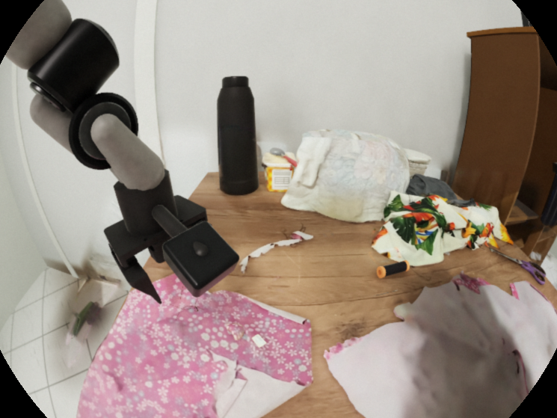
> Taking 0.98 meters as the threshold, is the long white fabric scrap seen at (295, 234) beyond it from the camera? True or false?
false
> Taking 0.2 meters as the threshold, is the tall black flask seen at (233, 137) beyond it from the camera? True or false?
true
> Taking 0.1 meters as the threshold, is the purple handled scissors seen at (516, 261) beyond it from the camera? True or false?
true
> Taking 0.9 meters as the threshold, is the spot at (380, 219) beyond it from the camera? True or false?
false
> Taking 0.51 meters as the threshold, is the cream floral cloth seen at (425, 218) beyond it from the camera? True or false?
false
